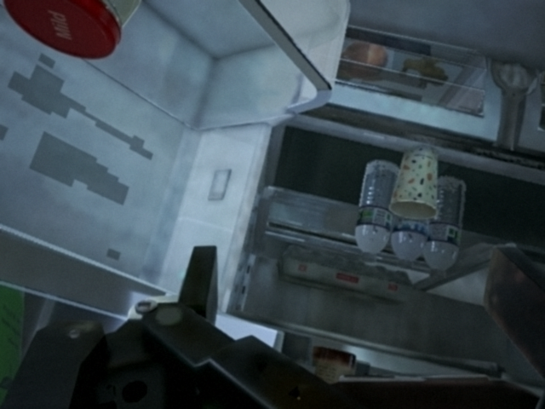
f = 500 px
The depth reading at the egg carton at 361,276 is one hundred three centimetres.
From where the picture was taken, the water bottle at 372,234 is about ninety-two centimetres away.
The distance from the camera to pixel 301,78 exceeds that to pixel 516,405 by thirty-nine centimetres.
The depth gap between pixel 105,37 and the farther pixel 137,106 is twenty centimetres.
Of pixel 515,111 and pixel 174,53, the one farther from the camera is pixel 515,111.
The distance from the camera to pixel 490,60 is ninety-two centimetres.
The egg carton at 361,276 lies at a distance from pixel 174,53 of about sixty-five centimetres.
